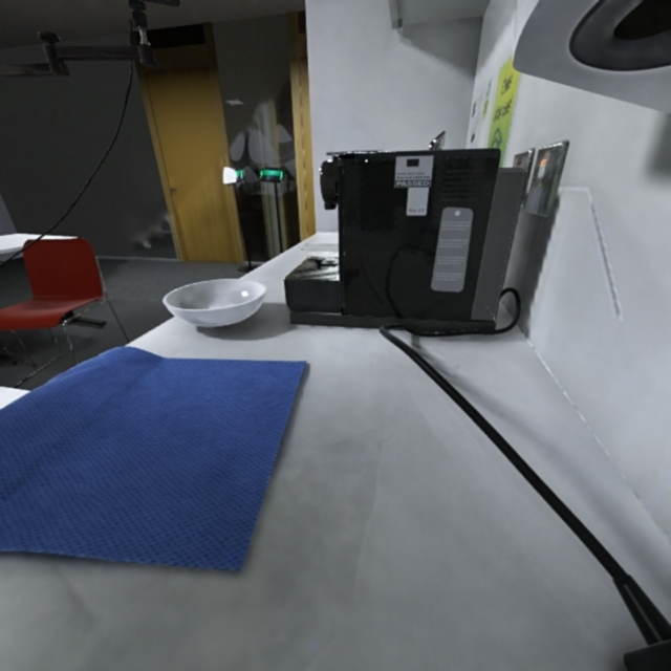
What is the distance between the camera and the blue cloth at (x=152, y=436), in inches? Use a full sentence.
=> Seen from the camera, the blue cloth at (x=152, y=436) lies at a depth of 11.7 inches.
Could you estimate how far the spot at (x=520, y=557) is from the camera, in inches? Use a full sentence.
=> The distance between the lens and the spot at (x=520, y=557) is 7.9 inches.
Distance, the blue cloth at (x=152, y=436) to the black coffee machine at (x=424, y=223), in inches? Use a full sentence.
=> Measured point to point, the blue cloth at (x=152, y=436) and the black coffee machine at (x=424, y=223) are 15.5 inches apart.
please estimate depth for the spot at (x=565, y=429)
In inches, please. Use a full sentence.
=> The camera sees the spot at (x=565, y=429) at a depth of 11.8 inches.
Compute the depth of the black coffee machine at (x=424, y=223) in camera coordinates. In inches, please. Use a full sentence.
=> The distance from the camera to the black coffee machine at (x=424, y=223) comes out to 16.6 inches.
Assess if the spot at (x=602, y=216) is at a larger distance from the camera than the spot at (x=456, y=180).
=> No
